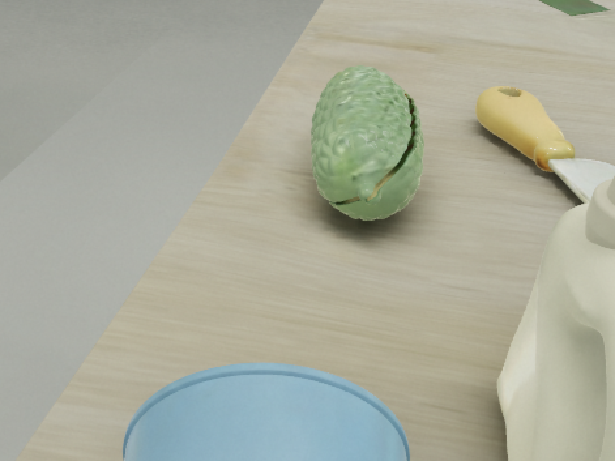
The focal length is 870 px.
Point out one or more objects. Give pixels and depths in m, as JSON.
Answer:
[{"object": "toy knife", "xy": [521, 119], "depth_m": 0.362}, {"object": "green toy vegetable", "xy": [380, 158], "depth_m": 0.292}]

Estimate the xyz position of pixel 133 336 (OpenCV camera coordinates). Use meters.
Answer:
(-0.052, 0.031, 0.258)

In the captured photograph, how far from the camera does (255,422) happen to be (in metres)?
0.15

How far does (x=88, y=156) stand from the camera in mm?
1906

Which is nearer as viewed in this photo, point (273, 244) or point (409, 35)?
point (273, 244)

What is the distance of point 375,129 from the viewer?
0.967 ft

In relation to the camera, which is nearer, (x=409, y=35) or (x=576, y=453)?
(x=576, y=453)

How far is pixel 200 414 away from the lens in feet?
0.52

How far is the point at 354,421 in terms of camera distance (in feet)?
0.53

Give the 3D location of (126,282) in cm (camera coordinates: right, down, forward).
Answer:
(-32.1, 9.2, 152.3)

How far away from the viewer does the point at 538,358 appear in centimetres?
19.9

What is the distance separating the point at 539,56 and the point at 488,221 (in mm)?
178

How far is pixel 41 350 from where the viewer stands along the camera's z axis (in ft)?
4.47

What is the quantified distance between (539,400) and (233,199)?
16.2cm

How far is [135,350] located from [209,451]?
107mm

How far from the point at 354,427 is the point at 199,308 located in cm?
11.9

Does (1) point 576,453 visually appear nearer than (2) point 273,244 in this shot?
Yes

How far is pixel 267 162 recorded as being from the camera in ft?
1.16
